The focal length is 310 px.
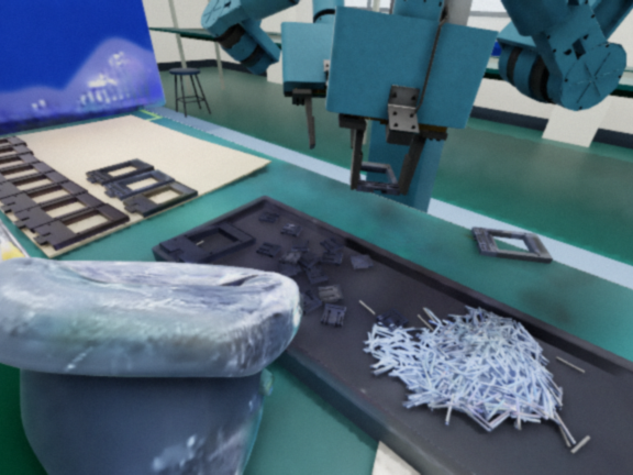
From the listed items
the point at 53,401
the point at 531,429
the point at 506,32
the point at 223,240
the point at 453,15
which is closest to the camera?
the point at 53,401

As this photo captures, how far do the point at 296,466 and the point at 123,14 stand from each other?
962 millimetres

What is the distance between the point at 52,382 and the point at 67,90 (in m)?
0.800

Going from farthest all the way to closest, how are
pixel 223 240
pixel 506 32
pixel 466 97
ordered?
pixel 506 32
pixel 223 240
pixel 466 97

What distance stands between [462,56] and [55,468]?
1.309ft

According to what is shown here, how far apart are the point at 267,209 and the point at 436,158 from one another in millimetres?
519

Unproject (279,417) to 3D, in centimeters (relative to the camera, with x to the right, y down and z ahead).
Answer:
(-2.4, 12.4, 22.0)

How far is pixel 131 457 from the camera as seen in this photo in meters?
0.157

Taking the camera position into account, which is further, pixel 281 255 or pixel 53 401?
pixel 281 255

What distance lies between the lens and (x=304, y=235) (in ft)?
1.229

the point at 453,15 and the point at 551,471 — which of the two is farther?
the point at 453,15

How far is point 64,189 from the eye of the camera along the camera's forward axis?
0.474 metres

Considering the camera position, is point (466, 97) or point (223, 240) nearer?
point (466, 97)

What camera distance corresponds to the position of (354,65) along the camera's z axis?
278 mm

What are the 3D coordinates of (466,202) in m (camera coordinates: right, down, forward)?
(1.041, -0.241, 2.101)

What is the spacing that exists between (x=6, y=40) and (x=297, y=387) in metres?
0.844

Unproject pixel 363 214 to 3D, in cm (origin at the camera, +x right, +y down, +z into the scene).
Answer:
(6.8, -3.2, 44.0)

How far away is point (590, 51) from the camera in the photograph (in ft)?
1.073

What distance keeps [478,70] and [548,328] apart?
0.758 ft

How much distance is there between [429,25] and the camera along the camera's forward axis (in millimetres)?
258

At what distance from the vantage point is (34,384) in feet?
0.583

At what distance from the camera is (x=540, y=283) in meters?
0.327

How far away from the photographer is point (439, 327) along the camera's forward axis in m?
0.258
